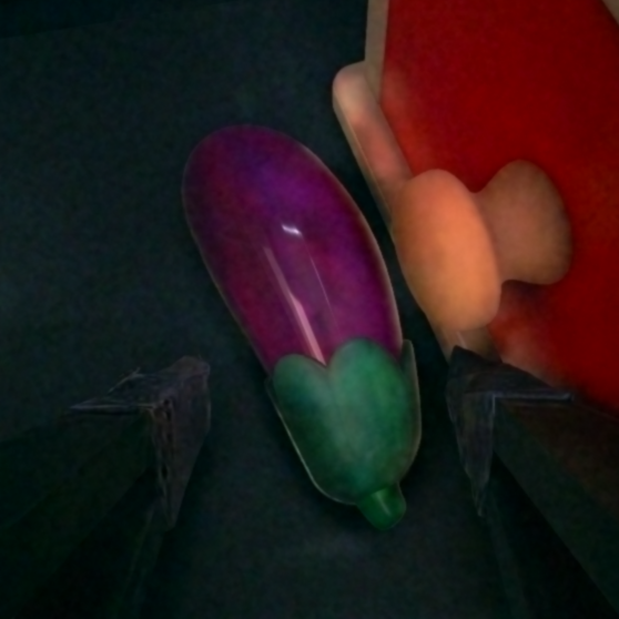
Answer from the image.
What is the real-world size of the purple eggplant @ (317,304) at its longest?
76 mm
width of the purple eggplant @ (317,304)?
30 mm
